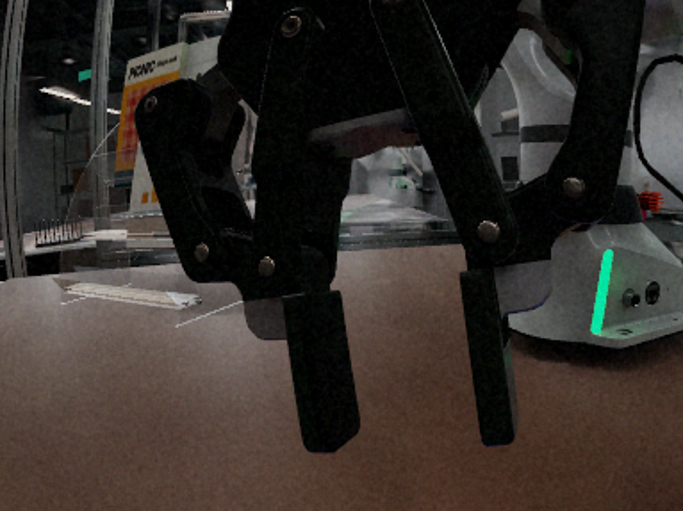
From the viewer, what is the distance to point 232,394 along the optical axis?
400mm

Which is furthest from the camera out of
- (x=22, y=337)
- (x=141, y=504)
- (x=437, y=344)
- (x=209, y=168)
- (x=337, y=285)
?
(x=337, y=285)

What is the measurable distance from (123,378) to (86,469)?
162 mm

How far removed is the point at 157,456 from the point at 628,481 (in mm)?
297

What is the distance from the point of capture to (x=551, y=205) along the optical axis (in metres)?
0.090

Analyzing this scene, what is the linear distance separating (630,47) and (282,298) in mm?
95

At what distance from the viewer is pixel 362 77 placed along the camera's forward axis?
109mm

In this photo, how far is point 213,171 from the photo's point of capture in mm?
145

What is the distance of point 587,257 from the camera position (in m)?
0.388

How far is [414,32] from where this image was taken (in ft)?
0.322

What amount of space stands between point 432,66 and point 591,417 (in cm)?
30.1

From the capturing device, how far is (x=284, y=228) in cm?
11.3

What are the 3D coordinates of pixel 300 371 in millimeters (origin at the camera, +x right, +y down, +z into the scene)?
(-10, 26, 112)

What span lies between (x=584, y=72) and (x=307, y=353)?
85 mm

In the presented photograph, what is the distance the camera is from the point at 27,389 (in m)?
0.417

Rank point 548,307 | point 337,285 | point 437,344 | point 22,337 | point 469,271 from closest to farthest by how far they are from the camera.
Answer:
point 469,271, point 548,307, point 437,344, point 22,337, point 337,285

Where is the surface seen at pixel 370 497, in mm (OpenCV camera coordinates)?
(11, 132, 250)

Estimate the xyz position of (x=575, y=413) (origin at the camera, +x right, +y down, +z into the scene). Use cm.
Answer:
(16.3, 11.4, 31.2)

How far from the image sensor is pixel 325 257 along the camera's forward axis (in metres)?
0.133

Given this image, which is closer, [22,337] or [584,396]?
[584,396]

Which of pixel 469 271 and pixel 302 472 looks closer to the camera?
pixel 469 271

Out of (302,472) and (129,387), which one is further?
(129,387)

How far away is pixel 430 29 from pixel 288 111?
0.036 meters
